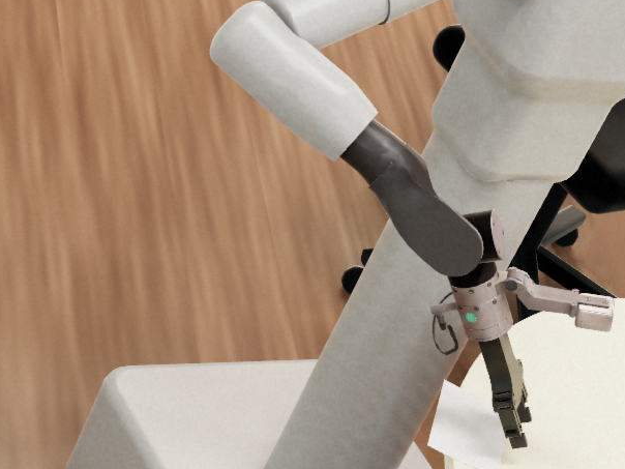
Operator: how far is it the white card at <457, 438> to pixel <498, 198>
(in metres) Roughly is fine.
Robot: 0.4
Operator: Depth-wise, which is further back, pixel <224, 334> or the white card at <457, 438>?
Robot: pixel <224, 334>
Operator: What's the depth of pixel <383, 387> in this frame? (in metres) Roughly is fine.
Robot: 3.3
Operator: Where along the depth axis is pixel <498, 198>, counting from the camera? (in metres) Roughly is fine.
Robot: 3.1
Operator: How far does the camera sit from pixel <110, 414>? (in metres) Roughly is fine.
Robot: 3.5
Operator: Range to pixel <617, 354>? (in metres) Roughly is fine.
Robot: 3.1
